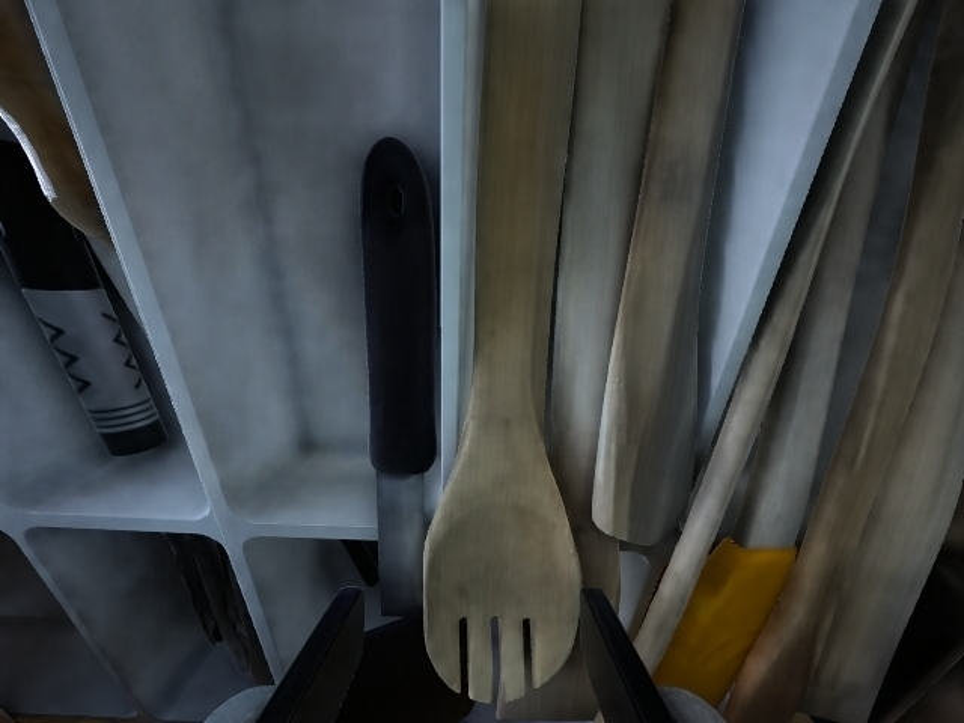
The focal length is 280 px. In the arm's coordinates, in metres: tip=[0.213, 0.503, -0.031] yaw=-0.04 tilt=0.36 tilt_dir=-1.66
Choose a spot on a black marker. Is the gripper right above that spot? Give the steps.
Black marker: pixel (83, 341)
Where the gripper would land: (472, 572)
Offset right in the image: about -0.167 m
Offset up in the image: about 0.077 m
Image right, in the arm's axes = (cos(yaw), sin(yaw)) = (cos(-0.04), sin(-0.04)) = (0.999, -0.040)
Image up, in the arm's axes = (-sin(yaw), cos(yaw)) = (0.040, 0.999)
Move = offset right * image right + offset up * image up = -0.167 * (0.999, -0.040) + 0.077 * (0.040, 0.999) = (-0.164, 0.084) m
Goal = tip + move = (0.213, 0.503) + (-0.164, 0.084) = (0.049, 0.587) m
Length of the move = sqrt((-0.164)^2 + 0.084^2) = 0.184 m
Lined up (within 0.02 m)? 0.184 >= 0.02, so no
